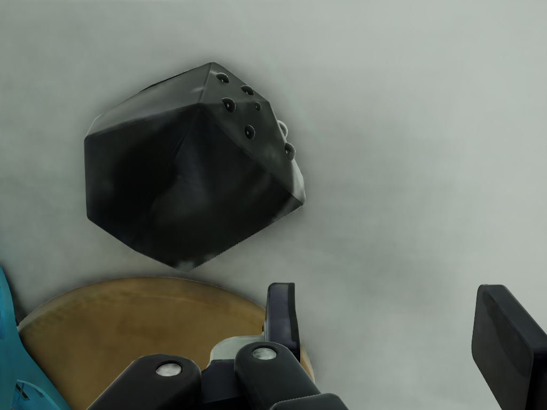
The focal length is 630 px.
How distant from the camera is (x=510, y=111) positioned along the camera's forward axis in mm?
249

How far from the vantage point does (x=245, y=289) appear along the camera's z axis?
294mm

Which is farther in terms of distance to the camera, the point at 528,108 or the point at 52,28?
the point at 528,108

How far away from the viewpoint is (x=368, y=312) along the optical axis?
1.001ft

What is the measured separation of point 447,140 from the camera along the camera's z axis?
25.5 centimetres

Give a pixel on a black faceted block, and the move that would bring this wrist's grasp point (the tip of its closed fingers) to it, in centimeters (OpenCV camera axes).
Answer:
[172, 207], offset (-6.4, -2.9, 4.2)

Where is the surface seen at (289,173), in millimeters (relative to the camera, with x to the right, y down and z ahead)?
(6, -12, 231)

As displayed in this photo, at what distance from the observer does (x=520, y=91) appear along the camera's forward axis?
0.244m

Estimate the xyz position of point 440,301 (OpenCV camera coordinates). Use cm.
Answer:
(8.1, 4.7, 30.3)

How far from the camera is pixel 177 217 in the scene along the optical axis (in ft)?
0.706

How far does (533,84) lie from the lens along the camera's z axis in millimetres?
243

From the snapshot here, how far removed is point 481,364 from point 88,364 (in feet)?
0.644

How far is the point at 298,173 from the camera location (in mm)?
239

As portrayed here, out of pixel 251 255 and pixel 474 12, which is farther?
pixel 251 255

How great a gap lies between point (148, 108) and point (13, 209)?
0.297ft

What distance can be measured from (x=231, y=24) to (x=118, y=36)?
0.041 meters

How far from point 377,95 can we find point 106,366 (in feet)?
0.581

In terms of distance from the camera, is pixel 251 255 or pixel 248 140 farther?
pixel 251 255
